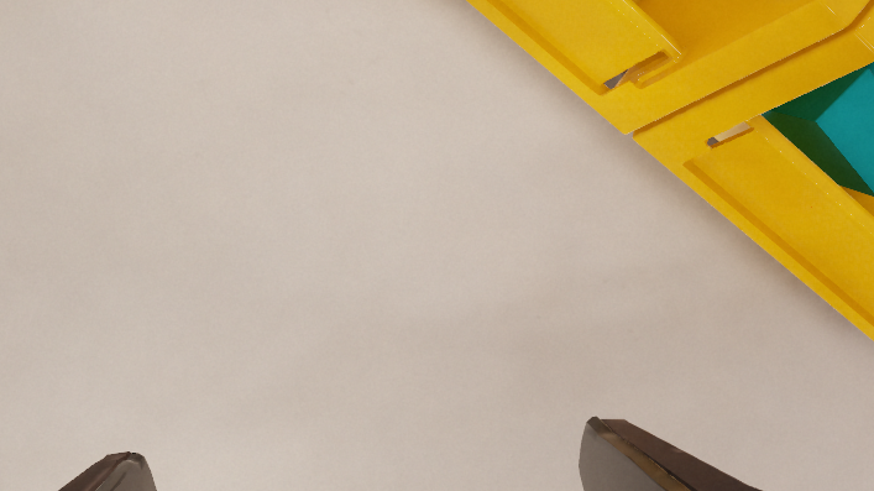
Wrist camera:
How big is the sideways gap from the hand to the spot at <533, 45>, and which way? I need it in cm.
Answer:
Right: 5.2 centimeters
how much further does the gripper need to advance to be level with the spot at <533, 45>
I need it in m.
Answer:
0.130 meters
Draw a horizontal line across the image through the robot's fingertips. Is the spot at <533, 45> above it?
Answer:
Yes
